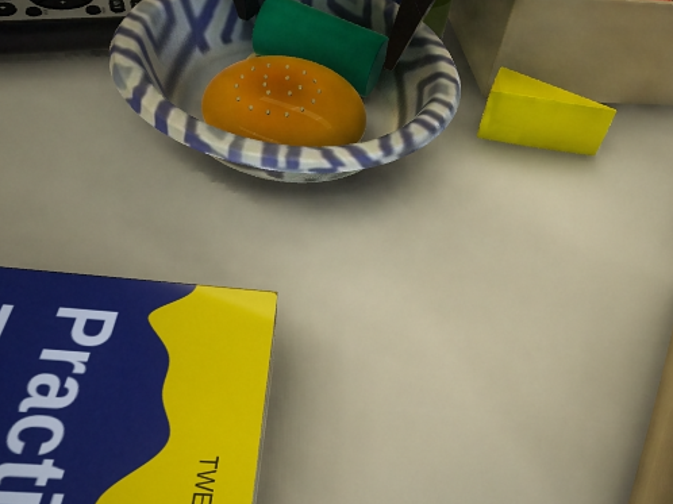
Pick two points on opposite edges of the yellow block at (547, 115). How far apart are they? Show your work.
Actual size: about 3.1 cm
Edge pixels: (536, 147), (558, 87)
Apparent size = sqrt((558 - 536)^2 + (147 - 87)^2) = 64 px
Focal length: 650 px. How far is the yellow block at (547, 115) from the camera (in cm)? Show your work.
Distance = focal length * actual size / apparent size = 650 * 3.1 / 64 = 31.5 cm
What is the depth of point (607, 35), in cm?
33.8
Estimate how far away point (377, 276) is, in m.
0.257
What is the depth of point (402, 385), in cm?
22.6
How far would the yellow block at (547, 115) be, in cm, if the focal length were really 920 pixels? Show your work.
Distance = focal length * actual size / apparent size = 920 * 3.1 / 64 = 44.6 cm
